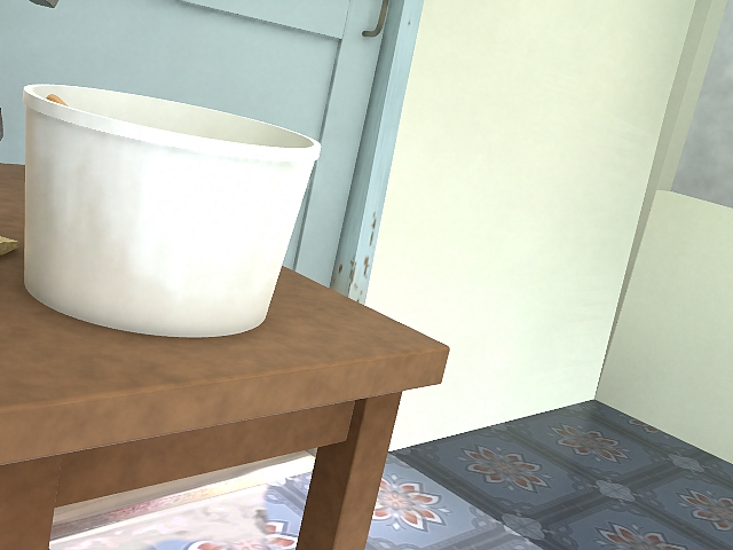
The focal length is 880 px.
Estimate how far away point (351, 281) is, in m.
1.872
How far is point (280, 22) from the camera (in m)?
1.596
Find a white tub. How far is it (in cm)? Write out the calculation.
Position in the image: (108, 221)
Opposite edges: (25, 191), (288, 244)
Size in the image = sqrt((288 - 25)^2 + (244 - 191)^2) = 268 px
Physical size: about 17.1 cm
Distance from the camera = focal length * physical size / size in the image = 880 * 17.1 / 268 = 56.1 cm
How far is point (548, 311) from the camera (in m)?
2.494
